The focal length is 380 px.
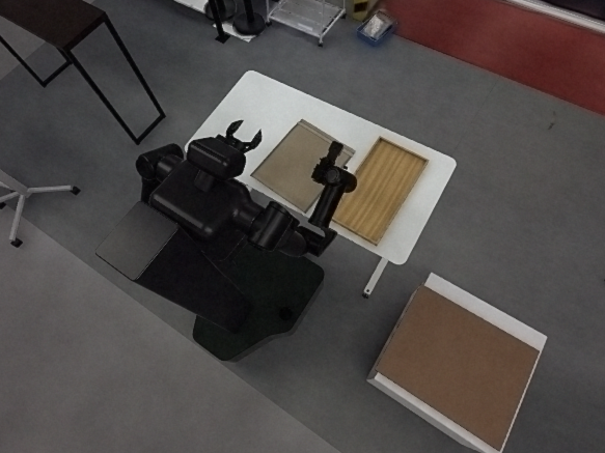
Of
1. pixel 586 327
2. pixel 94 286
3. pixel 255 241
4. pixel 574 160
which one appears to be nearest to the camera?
pixel 255 241

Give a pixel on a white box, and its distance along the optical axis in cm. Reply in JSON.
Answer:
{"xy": [456, 298], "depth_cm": 187.4}

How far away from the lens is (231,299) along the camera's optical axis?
164.6 centimetres

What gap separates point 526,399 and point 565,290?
2.273 ft

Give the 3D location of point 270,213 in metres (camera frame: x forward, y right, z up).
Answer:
(1.095, -0.093, 0.039)

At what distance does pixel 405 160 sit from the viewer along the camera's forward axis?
70.43 inches

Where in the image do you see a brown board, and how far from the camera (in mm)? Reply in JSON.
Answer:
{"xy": [435, 365], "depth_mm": 1746}

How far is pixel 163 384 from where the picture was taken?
2219 mm

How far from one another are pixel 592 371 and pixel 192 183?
235.6cm

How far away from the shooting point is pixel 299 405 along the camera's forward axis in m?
2.137

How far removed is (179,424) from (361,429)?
1.005 metres

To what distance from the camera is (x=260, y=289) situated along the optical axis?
2.067 metres

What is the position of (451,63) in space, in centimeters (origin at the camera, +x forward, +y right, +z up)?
(303.0, 119.4, 130.3)

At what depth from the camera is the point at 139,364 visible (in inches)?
89.30

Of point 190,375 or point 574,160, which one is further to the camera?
point 574,160

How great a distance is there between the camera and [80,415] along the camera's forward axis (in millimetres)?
2179

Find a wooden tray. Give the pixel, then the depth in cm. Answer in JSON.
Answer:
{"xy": [368, 210], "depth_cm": 170.2}

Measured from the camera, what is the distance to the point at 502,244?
2432 mm

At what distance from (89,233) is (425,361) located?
2.275 m

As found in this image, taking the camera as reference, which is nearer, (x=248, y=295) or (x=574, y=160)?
(x=248, y=295)
